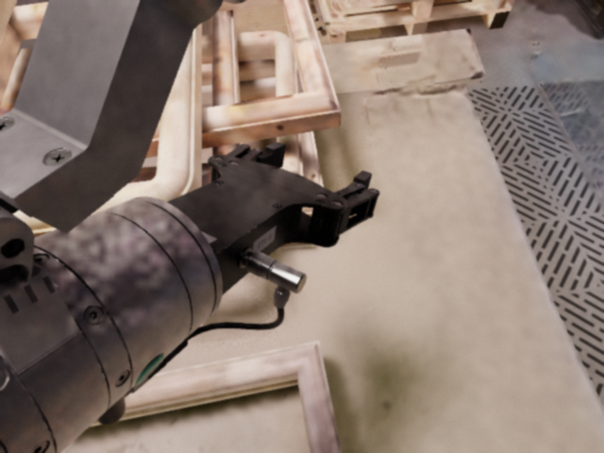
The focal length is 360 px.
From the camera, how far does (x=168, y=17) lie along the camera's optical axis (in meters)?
0.08

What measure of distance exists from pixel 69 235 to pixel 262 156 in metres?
0.16

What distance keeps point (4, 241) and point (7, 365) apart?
2.8 cm

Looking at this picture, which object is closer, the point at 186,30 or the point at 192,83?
the point at 186,30

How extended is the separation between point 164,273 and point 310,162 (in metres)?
0.43

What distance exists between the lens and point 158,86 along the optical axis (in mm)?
90

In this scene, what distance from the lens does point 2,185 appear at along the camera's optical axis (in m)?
0.07

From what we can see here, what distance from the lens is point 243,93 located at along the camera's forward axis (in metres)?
0.69

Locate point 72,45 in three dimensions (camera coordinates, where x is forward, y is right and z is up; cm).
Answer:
(8.3, -5.3, 4.2)

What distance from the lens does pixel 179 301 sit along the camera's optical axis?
0.383ft

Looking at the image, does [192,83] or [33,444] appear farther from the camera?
[192,83]

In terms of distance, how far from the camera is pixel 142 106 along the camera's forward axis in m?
0.09

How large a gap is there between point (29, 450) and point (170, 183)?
0.864 ft

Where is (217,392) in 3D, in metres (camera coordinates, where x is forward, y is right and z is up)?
(0.441, -0.104, -0.203)

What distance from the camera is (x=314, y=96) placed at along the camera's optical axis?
42.3cm

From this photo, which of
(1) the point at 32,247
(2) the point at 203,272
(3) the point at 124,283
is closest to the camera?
(1) the point at 32,247

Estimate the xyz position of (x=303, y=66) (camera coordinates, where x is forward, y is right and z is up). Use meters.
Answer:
(0.457, 0.002, 0.203)

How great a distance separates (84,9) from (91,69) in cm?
1.4

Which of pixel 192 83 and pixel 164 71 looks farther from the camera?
pixel 192 83

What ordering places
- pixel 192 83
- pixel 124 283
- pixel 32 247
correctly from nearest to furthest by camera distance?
pixel 32 247, pixel 124 283, pixel 192 83

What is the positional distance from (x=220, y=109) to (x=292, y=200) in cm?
27.8

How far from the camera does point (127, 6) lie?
0.08m

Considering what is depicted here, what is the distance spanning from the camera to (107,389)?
98 mm
